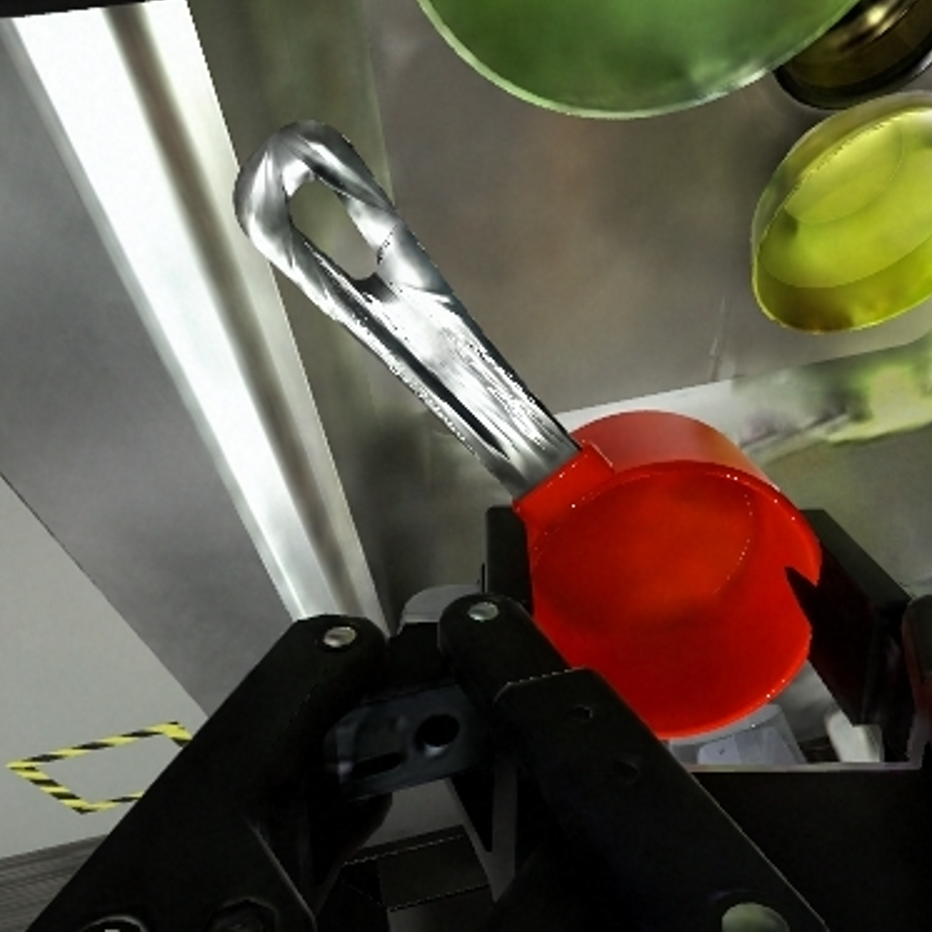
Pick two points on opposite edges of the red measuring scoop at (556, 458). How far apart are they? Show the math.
Real span ≈ 12.5 cm
Edge pixels: (252, 154), (784, 686)
Apparent span = sqrt((784 - 252)^2 + (686 - 154)^2) = 752 px
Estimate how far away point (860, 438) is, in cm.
51.3
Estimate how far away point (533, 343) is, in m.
0.44
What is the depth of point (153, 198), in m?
0.18
